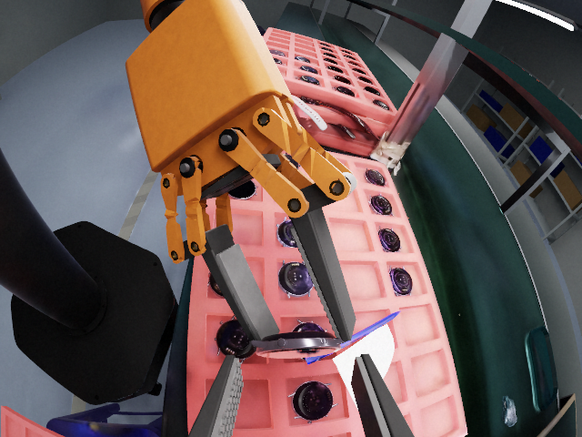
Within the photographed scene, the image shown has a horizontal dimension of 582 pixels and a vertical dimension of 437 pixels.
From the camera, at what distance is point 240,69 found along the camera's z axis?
0.311 feet

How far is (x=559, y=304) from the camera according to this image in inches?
17.58

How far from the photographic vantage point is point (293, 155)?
101 millimetres

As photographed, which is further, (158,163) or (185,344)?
(185,344)

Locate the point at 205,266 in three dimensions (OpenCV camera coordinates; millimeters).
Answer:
(-94, 52, 266)

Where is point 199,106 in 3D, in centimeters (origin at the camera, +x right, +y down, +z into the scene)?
(-4.2, -5.2, 10.5)

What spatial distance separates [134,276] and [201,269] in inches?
18.91

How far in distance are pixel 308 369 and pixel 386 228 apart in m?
0.241

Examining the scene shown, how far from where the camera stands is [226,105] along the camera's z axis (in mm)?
100

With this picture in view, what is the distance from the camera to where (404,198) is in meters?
0.477

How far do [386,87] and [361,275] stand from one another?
0.908 meters

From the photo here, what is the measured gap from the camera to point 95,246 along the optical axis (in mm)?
601

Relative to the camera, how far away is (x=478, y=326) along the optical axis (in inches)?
13.26

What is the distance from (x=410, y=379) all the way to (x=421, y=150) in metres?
0.601

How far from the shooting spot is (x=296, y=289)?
27.9cm

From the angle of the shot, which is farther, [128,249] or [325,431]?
[128,249]

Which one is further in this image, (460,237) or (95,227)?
(95,227)

